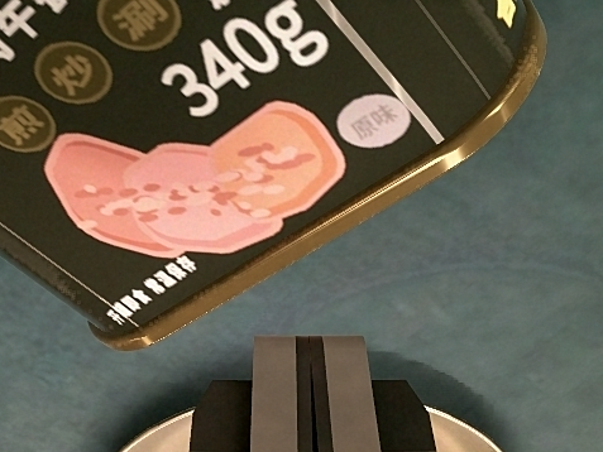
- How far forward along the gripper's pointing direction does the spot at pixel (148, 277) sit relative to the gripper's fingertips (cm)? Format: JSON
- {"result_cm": 3.7}
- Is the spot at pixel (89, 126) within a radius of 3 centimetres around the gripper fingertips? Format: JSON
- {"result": false}
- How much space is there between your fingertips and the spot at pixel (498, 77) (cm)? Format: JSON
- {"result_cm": 5.6}
